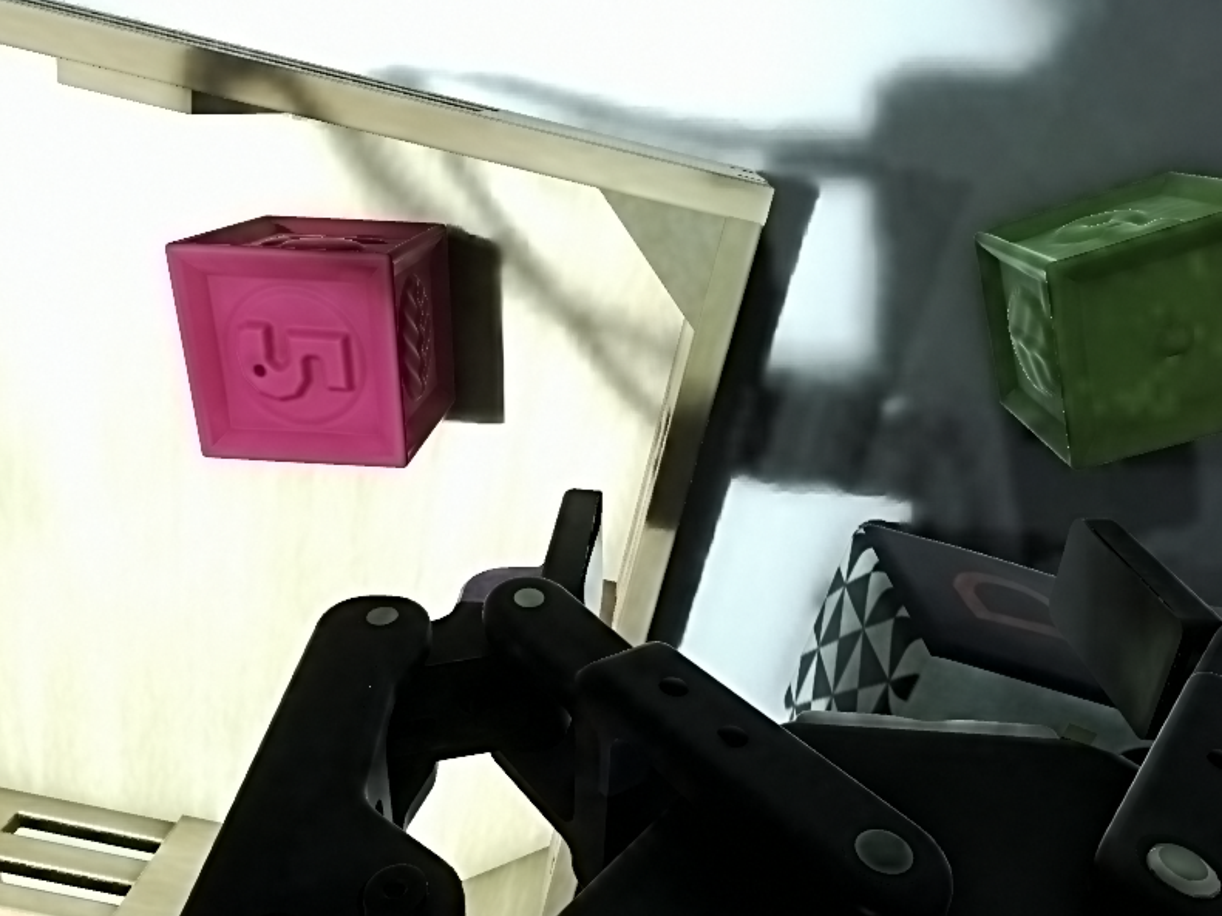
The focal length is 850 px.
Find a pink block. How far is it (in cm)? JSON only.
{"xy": [363, 305], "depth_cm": 20.5}
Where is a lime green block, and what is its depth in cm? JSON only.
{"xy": [1119, 352], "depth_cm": 20.4}
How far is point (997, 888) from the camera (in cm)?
7.8
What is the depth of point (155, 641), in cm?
31.0
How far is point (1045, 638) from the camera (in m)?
0.230
